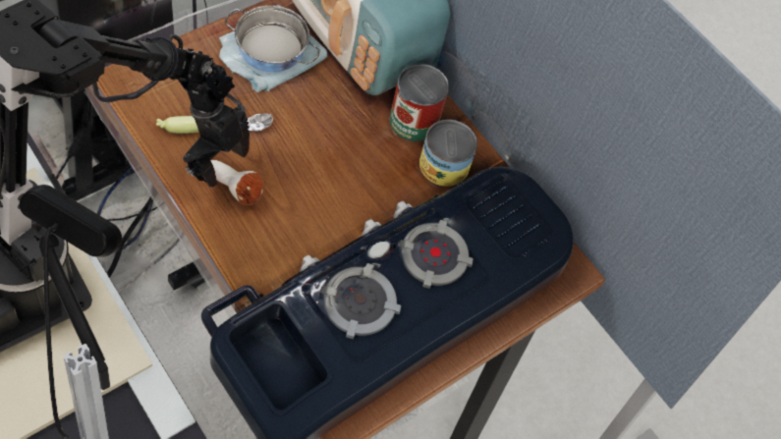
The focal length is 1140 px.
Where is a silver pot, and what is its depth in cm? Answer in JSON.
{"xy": [256, 40], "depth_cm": 156.6}
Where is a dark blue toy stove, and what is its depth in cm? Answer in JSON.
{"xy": [305, 356], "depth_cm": 128.6}
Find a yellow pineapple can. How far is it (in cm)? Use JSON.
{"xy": [450, 177], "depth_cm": 145.4}
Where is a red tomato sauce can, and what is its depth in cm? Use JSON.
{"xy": [407, 121], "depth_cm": 147.7}
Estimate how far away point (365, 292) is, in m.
1.311
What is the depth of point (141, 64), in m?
1.182
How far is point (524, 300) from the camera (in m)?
1.370
